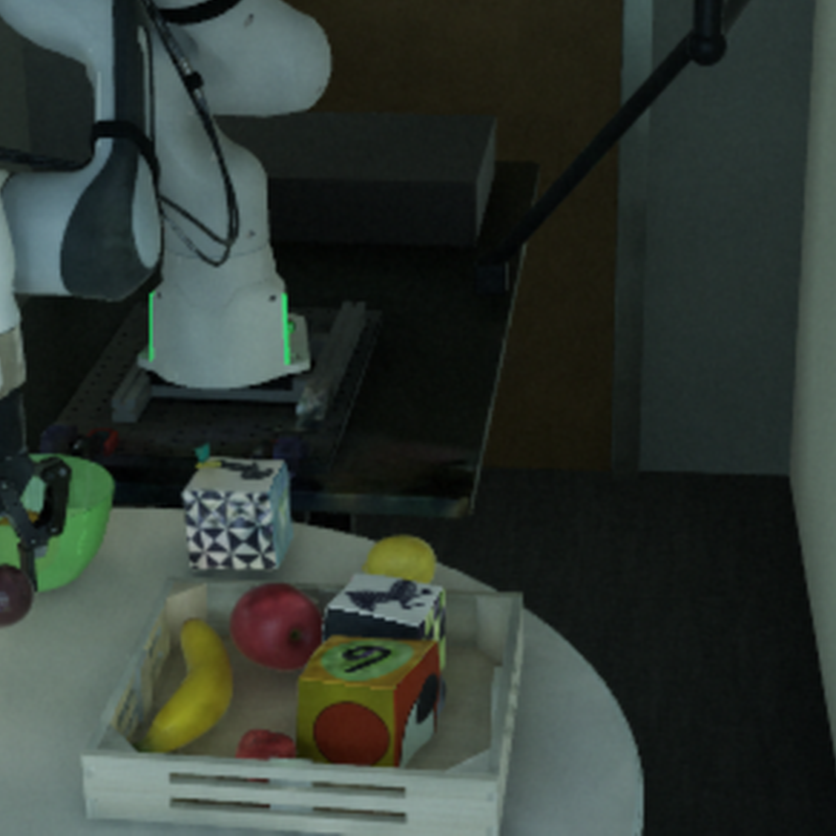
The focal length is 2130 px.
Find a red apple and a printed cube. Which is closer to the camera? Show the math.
Red apple: at (291, 642), depth ≈ 170.6 cm
Printed cube: at (225, 498), depth ≈ 188.5 cm
Compare the depths: 170.6 < 188.5
Closer to the camera: red apple
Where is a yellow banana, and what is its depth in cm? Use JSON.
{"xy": [208, 653], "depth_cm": 169.2}
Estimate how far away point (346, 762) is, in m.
1.57
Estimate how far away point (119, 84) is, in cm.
167.2
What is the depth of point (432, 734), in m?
1.63
